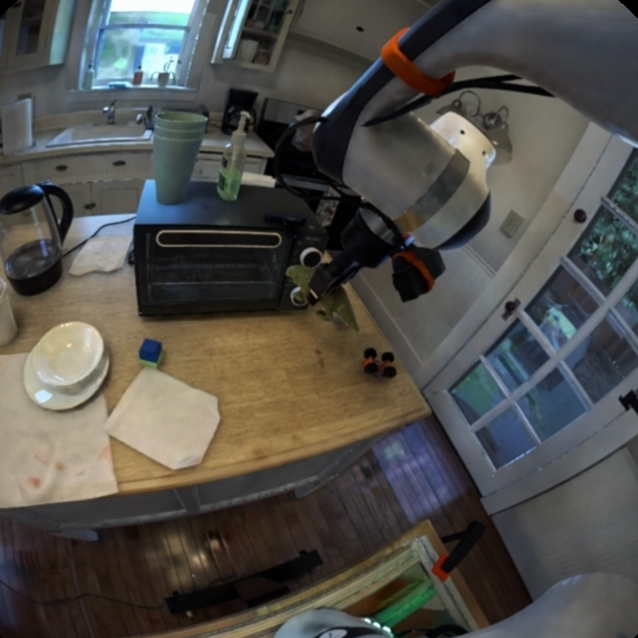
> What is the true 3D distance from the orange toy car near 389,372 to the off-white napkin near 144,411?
~18.0 in
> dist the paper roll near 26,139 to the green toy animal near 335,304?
~75.9 in
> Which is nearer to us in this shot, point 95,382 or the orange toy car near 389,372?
point 95,382
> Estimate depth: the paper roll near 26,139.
~35.5 in
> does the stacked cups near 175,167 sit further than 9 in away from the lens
yes
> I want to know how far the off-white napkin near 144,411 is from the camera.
~16.3 in
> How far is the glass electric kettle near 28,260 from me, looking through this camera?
~16.1 in
